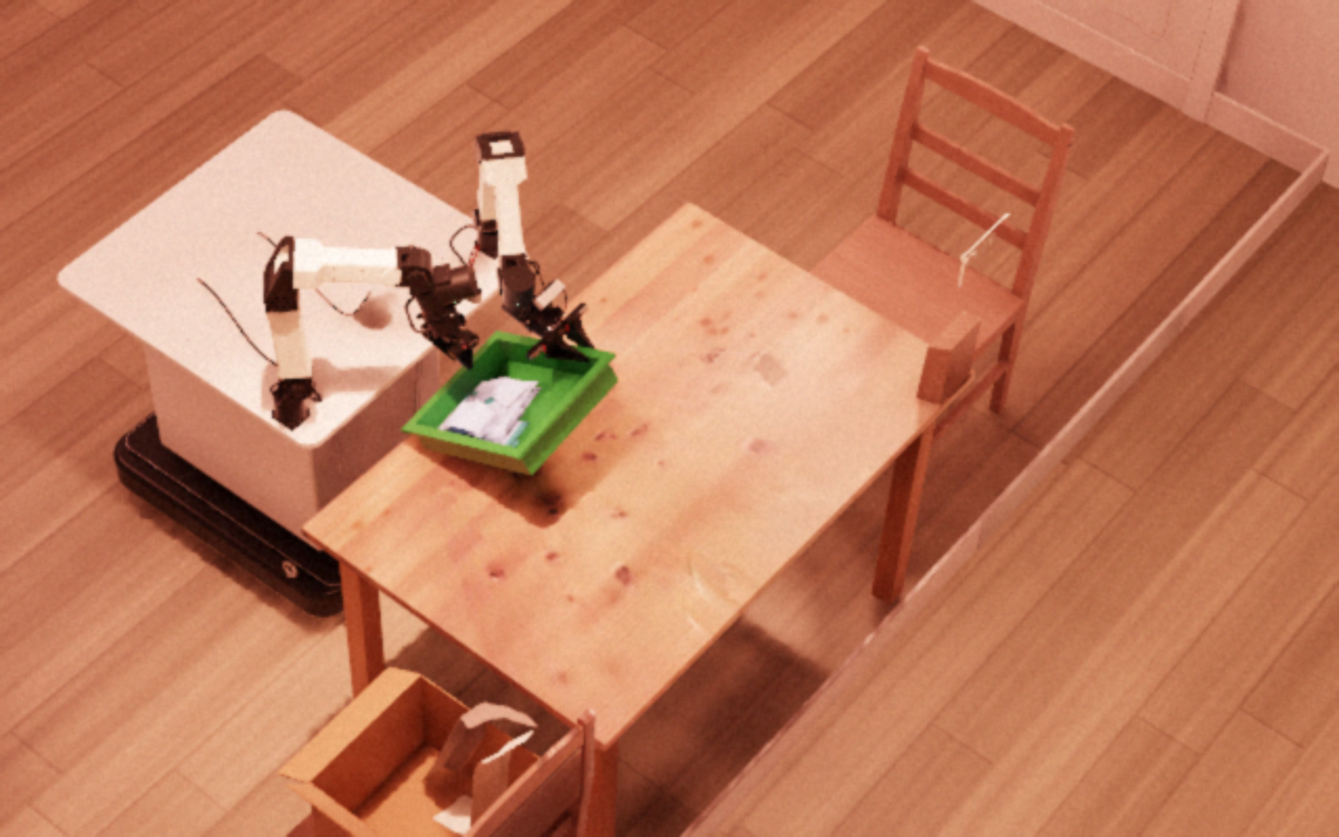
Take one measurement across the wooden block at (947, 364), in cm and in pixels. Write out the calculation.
True size: about 19.3 cm
Edge pixels: (938, 403), (961, 311)
Size in the image = sqrt((961 - 938)^2 + (403 - 311)^2) = 95 px
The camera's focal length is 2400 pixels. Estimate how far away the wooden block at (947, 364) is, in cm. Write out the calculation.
Depth = focal length * true size / size in the image = 2400 * 19.3 / 95 = 487.6 cm
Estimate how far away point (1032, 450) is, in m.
5.735
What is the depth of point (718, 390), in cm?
482.7
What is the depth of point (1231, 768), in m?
5.173
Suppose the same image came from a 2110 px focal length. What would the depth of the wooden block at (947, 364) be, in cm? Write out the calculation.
Depth = focal length * true size / size in the image = 2110 * 19.3 / 95 = 428.7 cm
